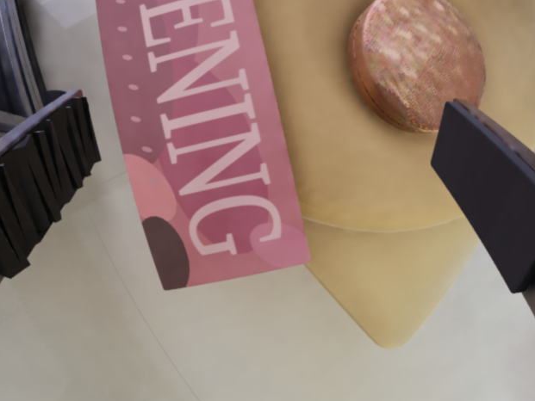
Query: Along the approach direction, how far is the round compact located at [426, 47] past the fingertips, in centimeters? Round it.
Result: Estimated 7 cm.
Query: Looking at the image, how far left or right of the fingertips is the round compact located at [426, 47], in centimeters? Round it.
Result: About 7 cm to the right, I think.
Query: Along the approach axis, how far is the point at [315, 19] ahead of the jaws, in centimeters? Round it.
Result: 9 cm or so.
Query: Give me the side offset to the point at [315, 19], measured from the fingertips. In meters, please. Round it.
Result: My estimate is 0.02 m to the right.
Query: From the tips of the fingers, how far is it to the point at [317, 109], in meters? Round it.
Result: I estimate 0.08 m.
